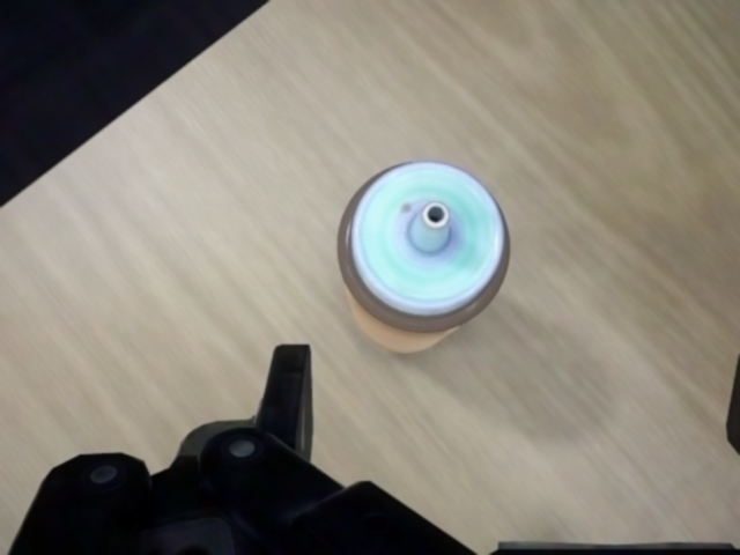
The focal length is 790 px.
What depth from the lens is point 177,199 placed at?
1.176 ft

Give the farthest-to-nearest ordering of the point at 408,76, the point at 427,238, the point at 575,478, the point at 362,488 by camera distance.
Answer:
the point at 408,76 → the point at 575,478 → the point at 427,238 → the point at 362,488

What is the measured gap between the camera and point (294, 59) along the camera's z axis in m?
0.37

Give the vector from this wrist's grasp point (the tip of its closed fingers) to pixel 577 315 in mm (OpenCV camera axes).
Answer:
(62, -1, 181)

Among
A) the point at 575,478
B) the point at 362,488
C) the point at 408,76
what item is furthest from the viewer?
the point at 408,76

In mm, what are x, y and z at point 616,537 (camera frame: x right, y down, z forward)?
(106, 112, 341)

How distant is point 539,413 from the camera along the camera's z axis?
1.140 feet

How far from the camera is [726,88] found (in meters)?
0.37

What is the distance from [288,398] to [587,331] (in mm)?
245

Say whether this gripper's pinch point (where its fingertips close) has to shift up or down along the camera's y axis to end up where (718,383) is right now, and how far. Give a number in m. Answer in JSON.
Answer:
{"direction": "down", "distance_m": 0.029}

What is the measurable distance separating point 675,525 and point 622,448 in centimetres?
3.9

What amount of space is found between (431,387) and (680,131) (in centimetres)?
16.5

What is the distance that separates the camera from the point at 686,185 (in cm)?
36.1

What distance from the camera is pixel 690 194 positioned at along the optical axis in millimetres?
361

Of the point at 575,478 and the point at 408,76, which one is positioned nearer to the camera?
the point at 575,478

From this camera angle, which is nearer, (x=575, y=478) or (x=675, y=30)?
(x=575, y=478)

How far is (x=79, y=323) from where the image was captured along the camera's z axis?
0.35 meters

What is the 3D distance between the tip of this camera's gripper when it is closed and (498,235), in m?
0.04

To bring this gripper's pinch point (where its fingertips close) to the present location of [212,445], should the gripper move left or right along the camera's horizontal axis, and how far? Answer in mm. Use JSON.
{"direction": "left", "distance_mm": 53}

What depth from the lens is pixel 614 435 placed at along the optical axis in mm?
346

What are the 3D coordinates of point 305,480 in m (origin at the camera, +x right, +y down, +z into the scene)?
(-0.009, 0.027, 0.106)

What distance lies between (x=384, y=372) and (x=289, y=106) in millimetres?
129

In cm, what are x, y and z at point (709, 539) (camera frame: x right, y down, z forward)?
(14.6, 11.3, 34.1)

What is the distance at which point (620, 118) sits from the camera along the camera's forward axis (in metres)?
0.36

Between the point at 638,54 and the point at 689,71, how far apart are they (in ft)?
0.08

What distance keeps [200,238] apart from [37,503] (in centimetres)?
26.1

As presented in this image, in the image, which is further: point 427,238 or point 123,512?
point 427,238
